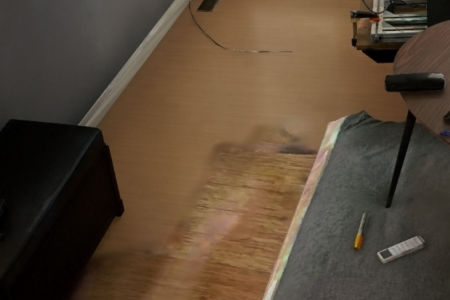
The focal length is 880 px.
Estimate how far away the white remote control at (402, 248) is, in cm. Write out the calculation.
True size ≈ 14.2 cm
Edges: (379, 258), (423, 240)
Apparent size = √((423 - 379)² + (258 - 240)²) = 48 px
Distance from the camera = focal length · true size / apparent size = 880 · 14.2 / 48 = 260.3 cm
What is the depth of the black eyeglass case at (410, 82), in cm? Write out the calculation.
True size ≈ 16.2 cm
Edges: (384, 82), (445, 82)
Apparent size = 445 - 384 = 61 px
Distance from the camera = focal length · true size / apparent size = 880 · 16.2 / 61 = 233.7 cm
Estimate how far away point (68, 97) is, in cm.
381.0
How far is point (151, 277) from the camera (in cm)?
324.2
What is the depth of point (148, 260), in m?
3.314
